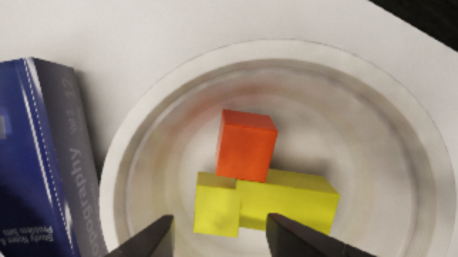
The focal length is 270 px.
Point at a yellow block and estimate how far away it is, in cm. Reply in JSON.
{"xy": [211, 208], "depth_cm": 15.4}
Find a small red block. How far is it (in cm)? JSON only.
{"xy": [243, 159], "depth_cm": 14.3}
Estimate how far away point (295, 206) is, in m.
0.149
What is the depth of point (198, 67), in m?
0.110
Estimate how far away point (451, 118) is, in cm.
15.8
